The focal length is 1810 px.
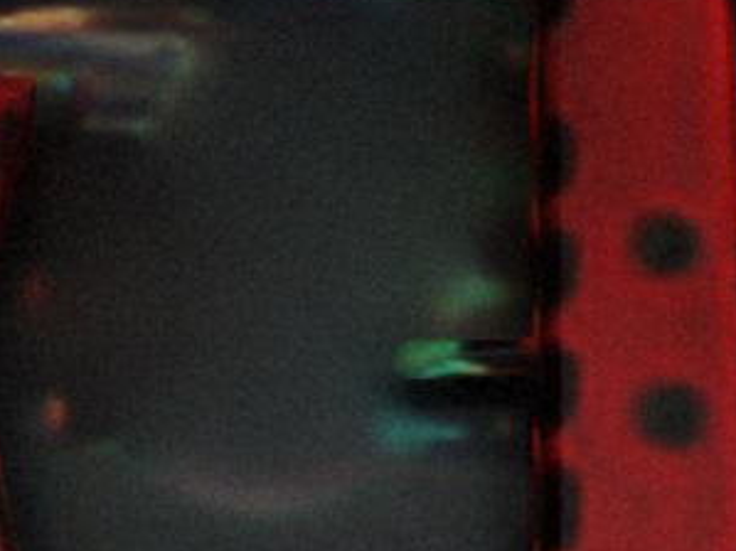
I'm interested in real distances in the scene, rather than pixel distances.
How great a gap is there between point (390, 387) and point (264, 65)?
28 mm

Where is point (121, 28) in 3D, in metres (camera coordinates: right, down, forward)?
(-0.020, -0.020, 0.145)

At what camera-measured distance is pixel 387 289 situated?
13.8 cm

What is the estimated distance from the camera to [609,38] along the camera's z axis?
134 millimetres

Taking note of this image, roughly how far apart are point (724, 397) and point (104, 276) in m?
0.047

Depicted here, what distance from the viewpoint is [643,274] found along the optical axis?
0.418 ft

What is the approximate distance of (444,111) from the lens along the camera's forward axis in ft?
0.470

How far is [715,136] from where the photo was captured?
0.131 metres

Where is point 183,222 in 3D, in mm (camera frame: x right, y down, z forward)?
(-14, -4, 140)

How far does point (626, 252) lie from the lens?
128 millimetres

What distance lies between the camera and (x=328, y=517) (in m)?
0.133

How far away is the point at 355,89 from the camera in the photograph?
0.144 meters

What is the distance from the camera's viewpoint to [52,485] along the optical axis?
0.133 m

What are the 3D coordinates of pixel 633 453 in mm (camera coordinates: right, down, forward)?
(18, 12, 123)
